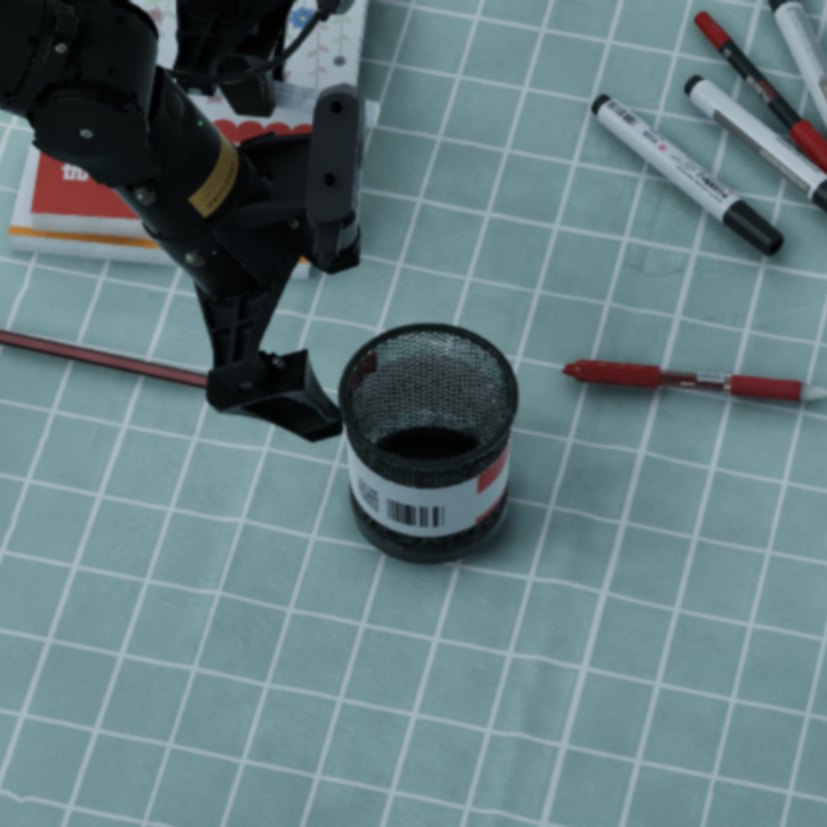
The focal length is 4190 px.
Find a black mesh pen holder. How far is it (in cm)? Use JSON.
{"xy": [391, 491], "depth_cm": 215.8}
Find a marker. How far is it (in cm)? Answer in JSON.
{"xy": [792, 28], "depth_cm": 240.5}
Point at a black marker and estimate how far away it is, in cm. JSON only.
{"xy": [776, 108], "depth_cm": 237.7}
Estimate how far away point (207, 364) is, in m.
2.29
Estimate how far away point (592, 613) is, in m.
2.19
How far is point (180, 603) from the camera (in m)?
2.20
